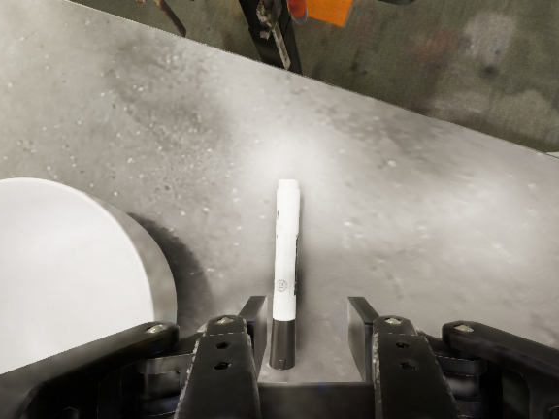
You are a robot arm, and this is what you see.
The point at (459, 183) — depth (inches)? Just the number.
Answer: 8.0
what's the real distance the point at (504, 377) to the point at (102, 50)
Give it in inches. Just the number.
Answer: 12.9
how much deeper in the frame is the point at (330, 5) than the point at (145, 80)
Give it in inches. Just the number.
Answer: 38.5
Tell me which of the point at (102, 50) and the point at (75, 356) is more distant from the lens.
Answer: point at (102, 50)
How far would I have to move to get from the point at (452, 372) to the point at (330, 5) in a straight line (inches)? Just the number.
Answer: 57.5
